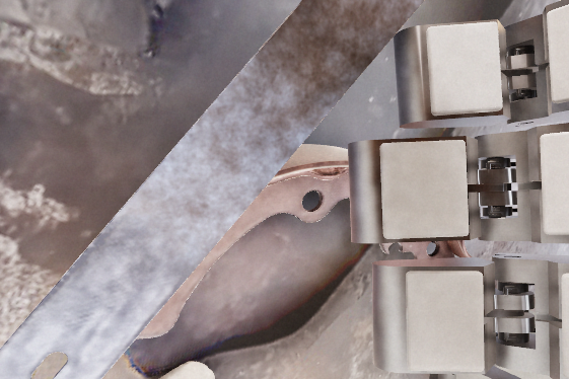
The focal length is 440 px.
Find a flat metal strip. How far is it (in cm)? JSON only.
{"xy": [68, 324], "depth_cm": 11.9}
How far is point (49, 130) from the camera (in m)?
0.173
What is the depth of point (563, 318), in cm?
11.1
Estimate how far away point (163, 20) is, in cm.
18.0
